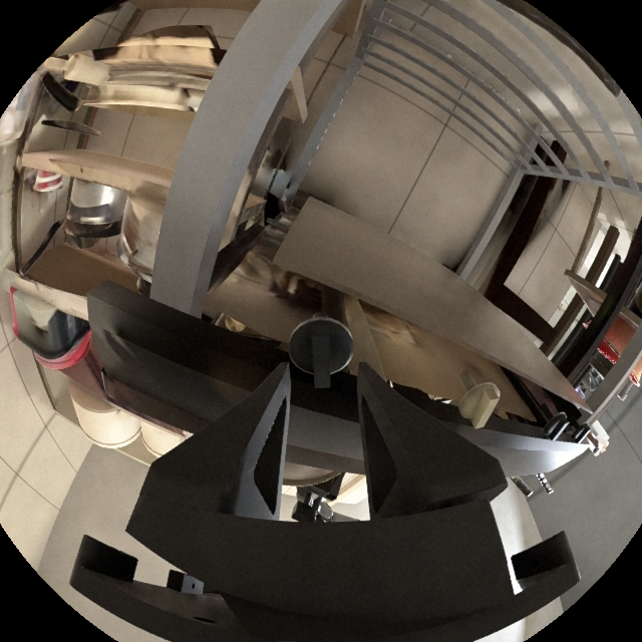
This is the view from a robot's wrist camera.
distance from camera to the low stand near (586, 296)?
A) 34.9 cm
B) 55.7 cm
C) 88.9 cm
B)
What's the camera's distance to the cream tub near (88, 410)?
A) 140.4 cm
B) 64.9 cm
C) 303.8 cm
B)
Depth reading at the dark pan near (76, 238)?
A) 30.8 cm
B) 76.5 cm
C) 48.5 cm
C)
